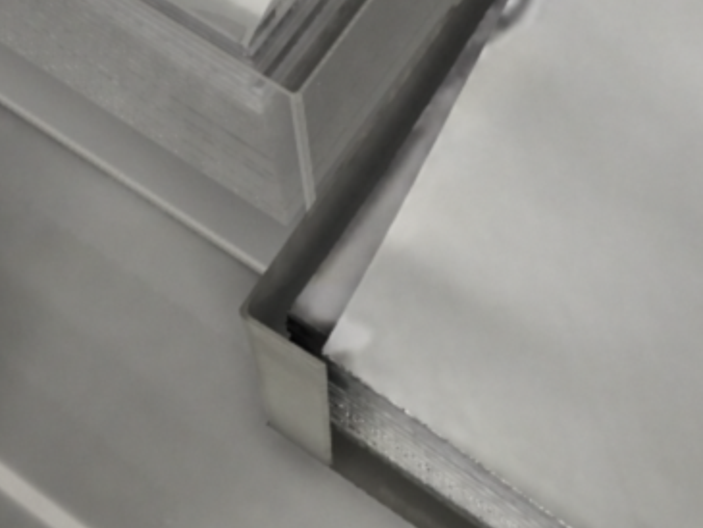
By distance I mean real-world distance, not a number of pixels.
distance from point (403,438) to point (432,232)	2.5 inches.
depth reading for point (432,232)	11.9 inches.
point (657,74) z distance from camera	12.1 inches.
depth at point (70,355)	15.5 inches.
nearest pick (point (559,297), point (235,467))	Point (559,297).
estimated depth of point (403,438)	13.3 inches.
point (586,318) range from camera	11.8 inches.
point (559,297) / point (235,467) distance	5.0 inches.
